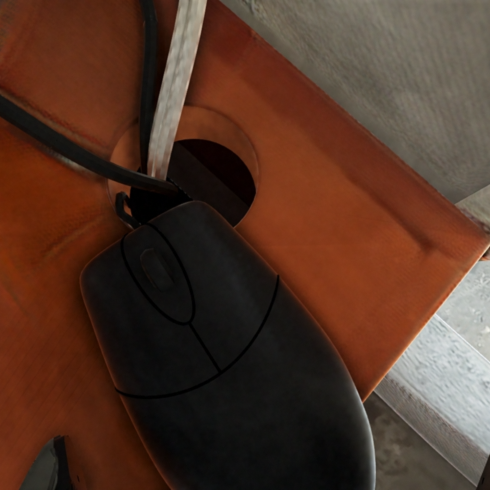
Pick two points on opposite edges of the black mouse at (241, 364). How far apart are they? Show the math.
True size ≈ 5.5 cm
Endpoints: (131, 420), (319, 325)
Size in pixels = √((319 − 131)² + (420 − 325)²) = 211 px
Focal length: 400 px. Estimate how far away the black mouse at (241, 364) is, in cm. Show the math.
Distance = focal length × true size / size in pixels = 400 × 5.5 / 211 = 10.4 cm
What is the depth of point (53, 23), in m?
0.153
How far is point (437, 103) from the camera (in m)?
0.124
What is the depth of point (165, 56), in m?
0.155
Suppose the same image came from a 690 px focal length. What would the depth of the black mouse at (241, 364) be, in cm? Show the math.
Distance = focal length × true size / size in pixels = 690 × 5.5 / 211 = 18.0 cm
